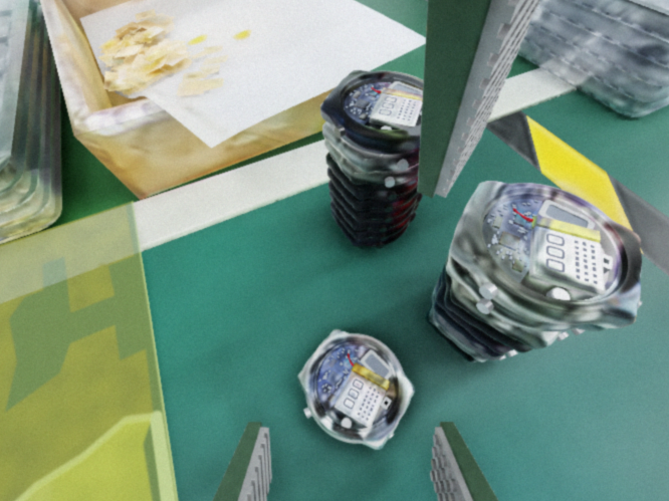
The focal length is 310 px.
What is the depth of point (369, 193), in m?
0.14
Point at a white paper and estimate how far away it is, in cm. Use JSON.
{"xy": [283, 5], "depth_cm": 24.6}
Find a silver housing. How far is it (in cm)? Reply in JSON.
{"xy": [369, 413], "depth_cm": 12.9}
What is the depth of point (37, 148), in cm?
19.7
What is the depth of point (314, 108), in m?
0.23
